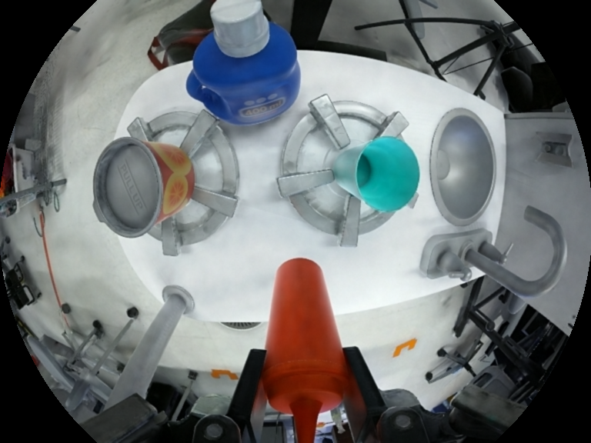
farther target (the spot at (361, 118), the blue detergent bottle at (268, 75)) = The spot at (361, 118).
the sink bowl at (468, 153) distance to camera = 9.3 inches.
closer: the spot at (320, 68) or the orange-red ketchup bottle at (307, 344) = The orange-red ketchup bottle at (307, 344).
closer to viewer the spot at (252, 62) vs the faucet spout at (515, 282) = The spot at (252, 62).
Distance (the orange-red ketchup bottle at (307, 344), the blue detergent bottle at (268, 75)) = 4.7 inches.
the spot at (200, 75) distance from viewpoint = 3.0 inches.
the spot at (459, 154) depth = 9.8 inches.
